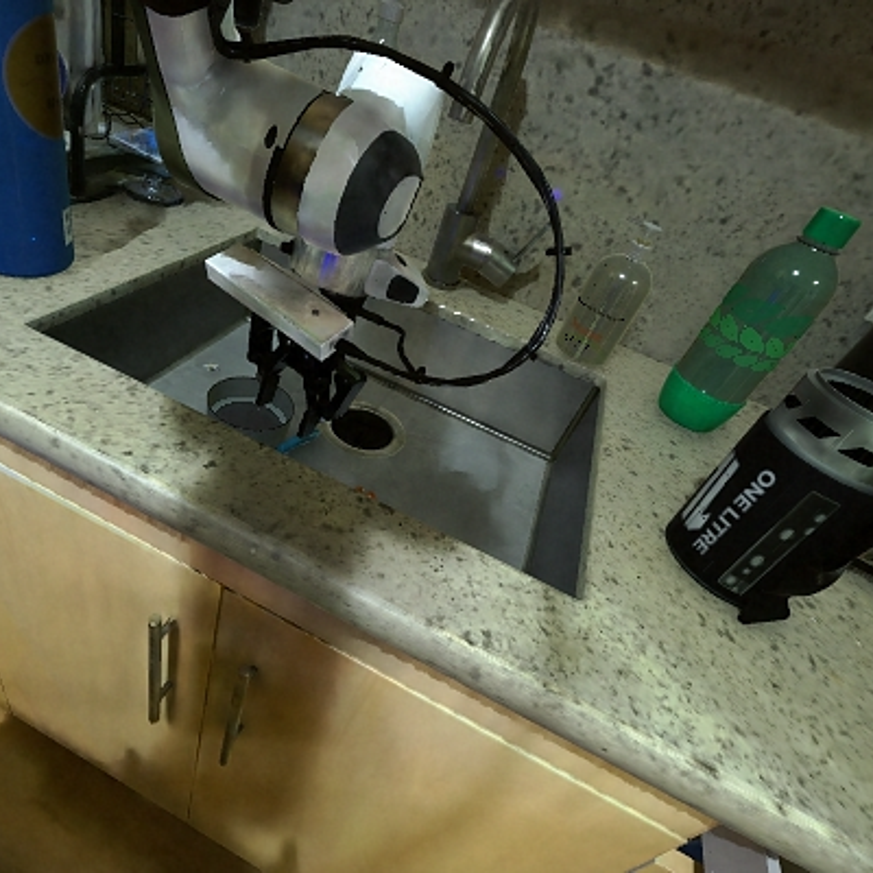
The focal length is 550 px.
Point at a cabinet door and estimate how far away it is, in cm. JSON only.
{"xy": [77, 666], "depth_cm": 69.5}
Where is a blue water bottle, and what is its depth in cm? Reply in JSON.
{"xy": [20, 180], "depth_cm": 48.1}
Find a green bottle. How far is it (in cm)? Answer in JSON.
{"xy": [686, 393], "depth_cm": 64.3}
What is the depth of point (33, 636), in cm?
69.7
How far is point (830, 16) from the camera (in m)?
0.56
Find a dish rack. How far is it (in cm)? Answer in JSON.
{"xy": [90, 147], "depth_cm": 70.5}
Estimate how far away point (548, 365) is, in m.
0.74
